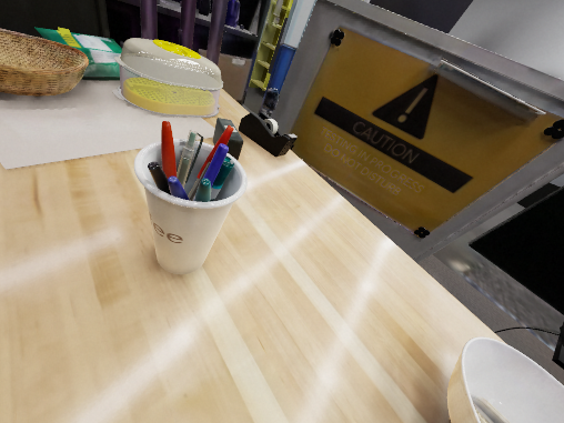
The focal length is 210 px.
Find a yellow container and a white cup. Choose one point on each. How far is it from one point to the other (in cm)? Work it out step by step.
Yellow container: at (179, 103), depth ≈ 48.8 cm
White cup: at (177, 239), depth ≈ 18.5 cm
Difference across the image ≈ 30.4 cm
Depth difference = 48.8 - 18.5 = 30.3 cm
Distance = √(difference across the image² + depth difference²) = √(30.4² + 30.3²) = 42.9 cm
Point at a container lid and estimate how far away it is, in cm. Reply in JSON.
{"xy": [169, 58], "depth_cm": 43.2}
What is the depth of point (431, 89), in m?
0.83
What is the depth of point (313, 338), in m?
0.24
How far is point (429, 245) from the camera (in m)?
1.06
